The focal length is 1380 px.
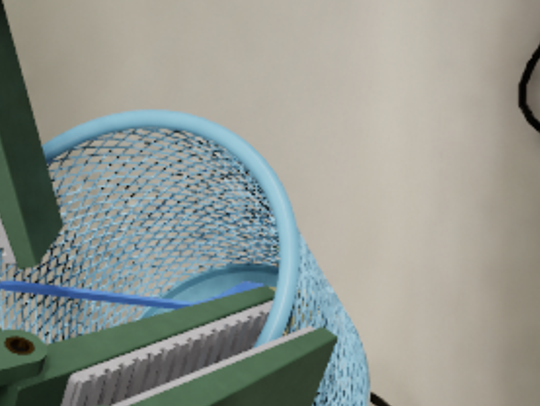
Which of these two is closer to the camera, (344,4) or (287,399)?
(287,399)

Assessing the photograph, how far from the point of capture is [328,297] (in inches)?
14.13

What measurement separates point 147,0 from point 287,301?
0.983 feet

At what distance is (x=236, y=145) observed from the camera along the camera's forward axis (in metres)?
0.335

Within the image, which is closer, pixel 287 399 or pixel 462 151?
pixel 287 399

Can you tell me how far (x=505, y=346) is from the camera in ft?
1.571

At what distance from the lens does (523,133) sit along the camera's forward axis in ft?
1.675

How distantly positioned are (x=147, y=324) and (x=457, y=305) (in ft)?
0.702

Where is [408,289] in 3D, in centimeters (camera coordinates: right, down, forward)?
(4.9, 3.1, 49.8)

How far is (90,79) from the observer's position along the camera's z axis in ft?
1.898

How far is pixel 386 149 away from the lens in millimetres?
524

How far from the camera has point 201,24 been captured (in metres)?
0.574

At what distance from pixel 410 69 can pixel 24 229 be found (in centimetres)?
25.0

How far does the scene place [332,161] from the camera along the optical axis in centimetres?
52.9

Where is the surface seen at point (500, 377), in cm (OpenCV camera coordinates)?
(7.8, 5.9, 47.5)

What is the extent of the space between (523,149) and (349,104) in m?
0.070

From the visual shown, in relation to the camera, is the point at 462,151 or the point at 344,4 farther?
the point at 344,4
